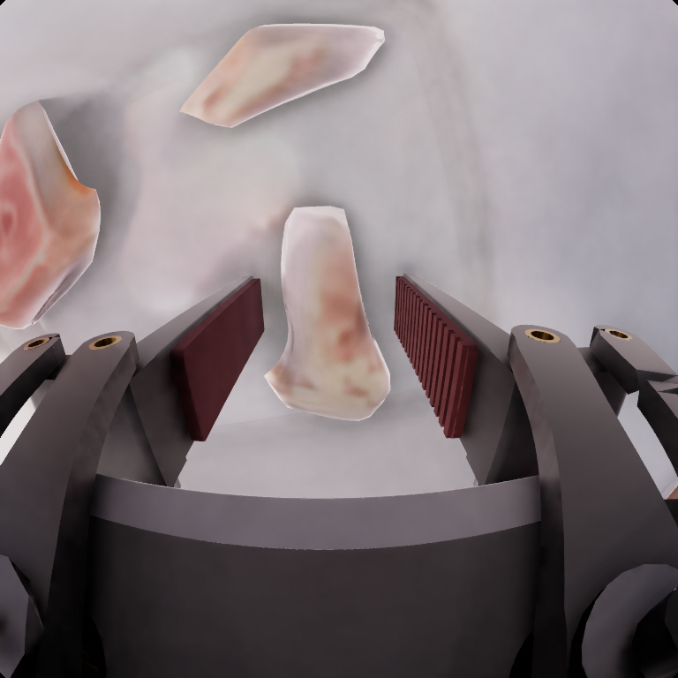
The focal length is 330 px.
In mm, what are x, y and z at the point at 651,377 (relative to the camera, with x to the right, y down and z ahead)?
(44, 5, 31)

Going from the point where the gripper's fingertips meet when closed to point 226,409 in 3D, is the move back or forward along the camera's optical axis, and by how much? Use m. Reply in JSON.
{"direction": "forward", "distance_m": 0.036}

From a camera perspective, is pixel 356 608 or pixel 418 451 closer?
pixel 356 608

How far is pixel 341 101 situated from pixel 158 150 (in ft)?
0.227

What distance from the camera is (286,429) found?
16.4cm

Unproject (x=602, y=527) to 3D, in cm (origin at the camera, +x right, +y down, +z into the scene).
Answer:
(1.7, 1.2, 1.3)

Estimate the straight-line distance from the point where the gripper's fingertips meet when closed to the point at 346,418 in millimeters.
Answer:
50

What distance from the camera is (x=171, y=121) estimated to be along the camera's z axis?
90 millimetres

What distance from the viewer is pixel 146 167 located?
0.323 ft

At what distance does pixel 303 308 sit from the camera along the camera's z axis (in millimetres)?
110

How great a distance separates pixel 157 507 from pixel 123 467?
0.117 ft

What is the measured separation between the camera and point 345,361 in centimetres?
11.9

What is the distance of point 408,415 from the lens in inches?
6.16

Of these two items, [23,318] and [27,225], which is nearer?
[27,225]

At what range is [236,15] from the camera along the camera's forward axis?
2.56 inches

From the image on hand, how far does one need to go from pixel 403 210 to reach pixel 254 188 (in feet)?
0.179

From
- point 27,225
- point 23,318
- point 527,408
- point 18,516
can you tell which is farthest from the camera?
point 23,318

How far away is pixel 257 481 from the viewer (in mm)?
145

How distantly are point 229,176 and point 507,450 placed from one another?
11.7 cm

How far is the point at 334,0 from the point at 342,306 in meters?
0.111

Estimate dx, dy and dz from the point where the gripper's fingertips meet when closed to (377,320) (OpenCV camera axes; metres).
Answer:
(0.020, 0.006, 0.011)

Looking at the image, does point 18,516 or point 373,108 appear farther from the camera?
point 373,108

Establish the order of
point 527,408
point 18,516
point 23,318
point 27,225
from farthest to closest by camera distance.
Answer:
1. point 23,318
2. point 27,225
3. point 527,408
4. point 18,516

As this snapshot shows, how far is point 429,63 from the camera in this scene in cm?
8.2

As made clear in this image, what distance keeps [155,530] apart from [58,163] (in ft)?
0.394

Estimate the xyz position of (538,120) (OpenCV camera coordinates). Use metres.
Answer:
(0.053, -0.058, 0.062)

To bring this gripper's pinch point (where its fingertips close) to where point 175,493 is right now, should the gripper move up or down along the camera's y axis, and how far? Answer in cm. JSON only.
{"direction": "down", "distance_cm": 2.7}
